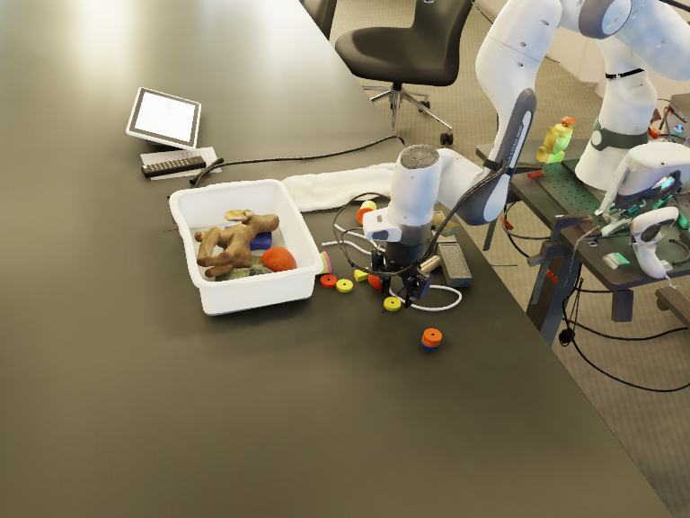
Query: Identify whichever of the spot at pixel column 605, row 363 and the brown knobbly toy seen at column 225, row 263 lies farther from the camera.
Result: Farther: the spot at pixel column 605, row 363
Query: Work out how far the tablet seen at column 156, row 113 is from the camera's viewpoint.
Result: Looks like 1.94 metres.
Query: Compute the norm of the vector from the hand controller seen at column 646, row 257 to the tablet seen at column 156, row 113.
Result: Around 1.32 metres, point to point.
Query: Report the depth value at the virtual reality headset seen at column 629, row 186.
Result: Maybe 1.46 metres.
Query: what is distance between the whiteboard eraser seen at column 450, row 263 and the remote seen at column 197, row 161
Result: Roughly 0.74 metres.
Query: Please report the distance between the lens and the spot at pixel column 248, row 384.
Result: It's roughly 1.29 metres from the lens.
